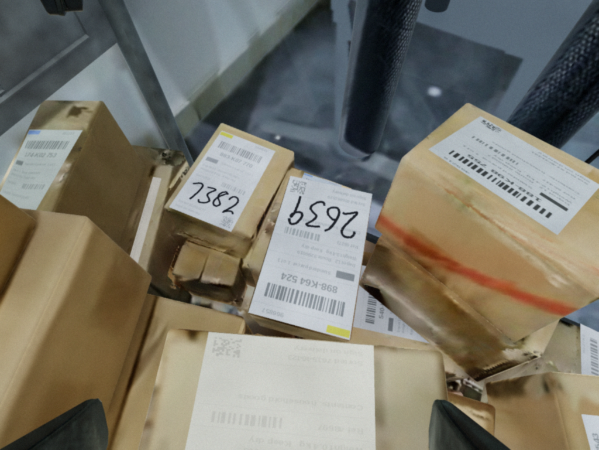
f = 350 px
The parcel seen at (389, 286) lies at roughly 356 mm from the camera.
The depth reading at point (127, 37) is 395 mm.
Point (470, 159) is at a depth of 253 mm.
